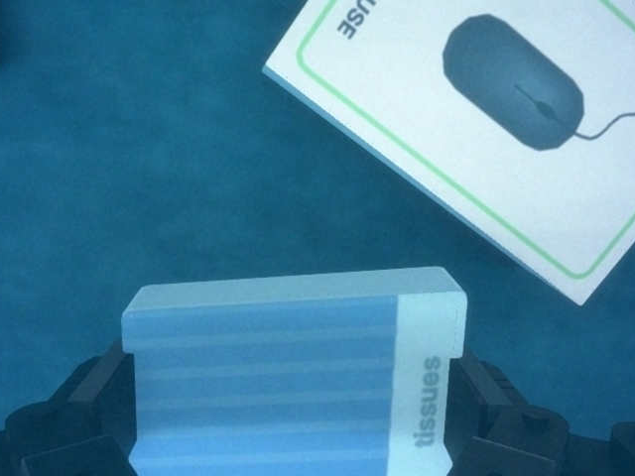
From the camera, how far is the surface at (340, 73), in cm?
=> 17.1 centimeters
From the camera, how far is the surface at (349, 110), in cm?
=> 17.3 centimeters
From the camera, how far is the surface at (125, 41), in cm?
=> 20.4 centimeters
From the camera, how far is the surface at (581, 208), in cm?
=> 18.2 centimeters
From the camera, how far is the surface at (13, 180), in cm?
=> 21.2 centimeters
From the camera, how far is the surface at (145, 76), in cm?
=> 20.6 centimeters
